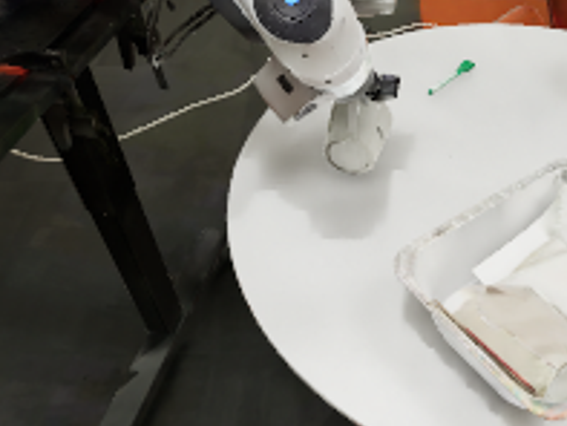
sensor-to-point [482, 326] distance (centimeters): 67.6
sensor-to-point [413, 44] distance (centimeters): 116.6
sensor-to-point [361, 205] distance (centimeters): 89.1
sensor-to-point [309, 148] distance (centimeters): 98.6
sensor-to-point [378, 113] distance (centimeters): 90.8
